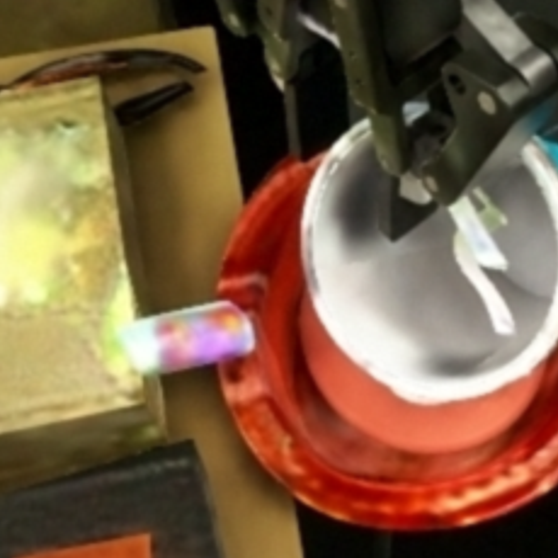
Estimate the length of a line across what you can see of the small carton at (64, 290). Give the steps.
True size ≈ 16.8 cm
Edges: (27, 87), (96, 460)
Size in pixels = √((96 - 27)² + (460 - 87)²) = 379 px
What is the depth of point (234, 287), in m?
0.452
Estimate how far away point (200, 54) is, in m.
0.548
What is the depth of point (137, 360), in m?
0.419
